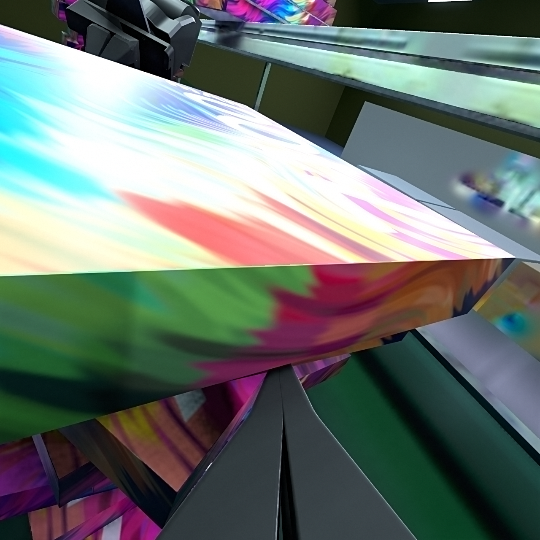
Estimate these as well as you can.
Query: How far off is pixel [143, 419] from the fingertips in each gripper direction? No need to be exact.
Result: 6cm to the left, 4cm down, 1cm forward
Query: What is the two-direction offset between the gripper axis and pixel [84, 4]? No need to be exact.
Result: 20cm to the left, 17cm up
Query: Is the gap between the fingertips and pixel [237, 400] smaller than 12cm? Answer yes or no.
Result: Yes
Query: Pixel [84, 4]: how far in front of the fingers, along the direction the hand points? No need to be exact.
Result: 32cm
